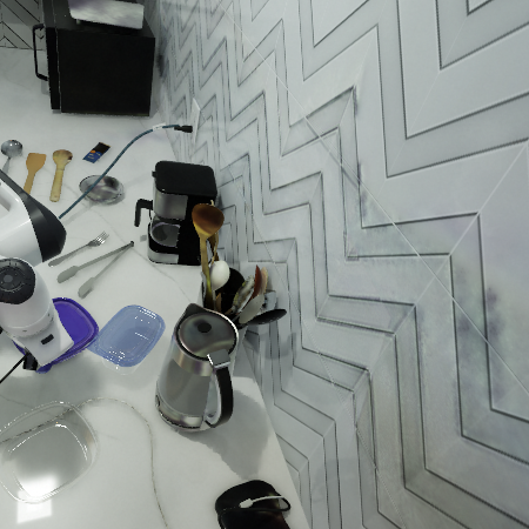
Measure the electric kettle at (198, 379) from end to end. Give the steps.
Real span ≈ 24.6 cm
Opposite edges: (188, 426), (213, 310)
Span in pixels = sqrt((213 - 188)^2 + (426 - 310)^2) = 119 px
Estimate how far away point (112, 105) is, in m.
1.806
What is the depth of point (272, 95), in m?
0.946
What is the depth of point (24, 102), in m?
1.780
